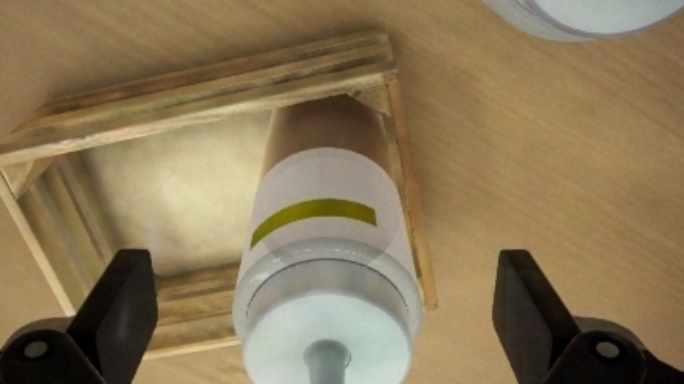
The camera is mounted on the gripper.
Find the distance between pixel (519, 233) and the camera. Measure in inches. 12.3 inches.
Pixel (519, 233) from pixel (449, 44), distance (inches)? 4.3 inches.
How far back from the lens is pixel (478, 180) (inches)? 11.7 inches.
